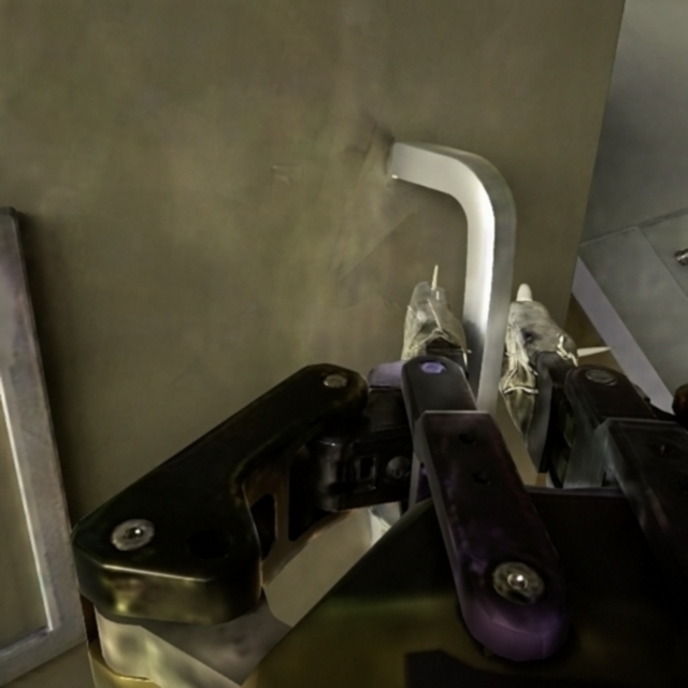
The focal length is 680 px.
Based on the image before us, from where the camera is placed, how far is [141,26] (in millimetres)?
109

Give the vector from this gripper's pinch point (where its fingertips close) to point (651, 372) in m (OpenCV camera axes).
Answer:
(0.143, 0.017, 0.216)

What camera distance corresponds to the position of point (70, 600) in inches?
5.26

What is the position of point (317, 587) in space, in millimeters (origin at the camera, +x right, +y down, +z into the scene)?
(-8, 70, 194)

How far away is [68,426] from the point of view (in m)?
0.12

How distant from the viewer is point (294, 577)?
0.606ft

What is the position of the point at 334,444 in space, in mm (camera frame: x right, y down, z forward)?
(-2, 17, 114)

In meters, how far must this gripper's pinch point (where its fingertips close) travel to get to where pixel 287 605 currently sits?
0.09

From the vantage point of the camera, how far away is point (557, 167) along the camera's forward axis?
0.685 ft

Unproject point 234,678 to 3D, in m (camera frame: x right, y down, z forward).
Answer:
(-0.012, 0.038, 0.076)

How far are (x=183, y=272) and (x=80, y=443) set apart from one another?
37 mm

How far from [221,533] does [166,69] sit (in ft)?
0.25

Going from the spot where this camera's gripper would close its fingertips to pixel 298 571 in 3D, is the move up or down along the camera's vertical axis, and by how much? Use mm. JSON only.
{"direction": "down", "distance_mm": 63}

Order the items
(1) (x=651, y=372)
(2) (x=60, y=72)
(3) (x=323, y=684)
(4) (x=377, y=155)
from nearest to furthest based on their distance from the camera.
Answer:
(3) (x=323, y=684), (2) (x=60, y=72), (4) (x=377, y=155), (1) (x=651, y=372)

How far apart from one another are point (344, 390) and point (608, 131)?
0.53 m

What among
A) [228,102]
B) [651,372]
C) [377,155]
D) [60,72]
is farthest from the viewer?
[651,372]

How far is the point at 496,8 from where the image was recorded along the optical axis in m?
0.17

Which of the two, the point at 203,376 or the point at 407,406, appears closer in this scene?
the point at 407,406

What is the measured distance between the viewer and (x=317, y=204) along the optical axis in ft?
0.48

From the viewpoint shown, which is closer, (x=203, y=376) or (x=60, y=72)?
(x=60, y=72)

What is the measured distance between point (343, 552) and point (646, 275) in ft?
1.21

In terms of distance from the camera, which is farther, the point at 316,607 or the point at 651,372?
the point at 651,372

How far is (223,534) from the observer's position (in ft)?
0.28

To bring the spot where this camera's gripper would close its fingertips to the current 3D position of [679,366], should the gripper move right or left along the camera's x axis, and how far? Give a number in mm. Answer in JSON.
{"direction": "right", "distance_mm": 188}

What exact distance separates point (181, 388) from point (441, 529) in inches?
2.74

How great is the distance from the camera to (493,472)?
0.09 m
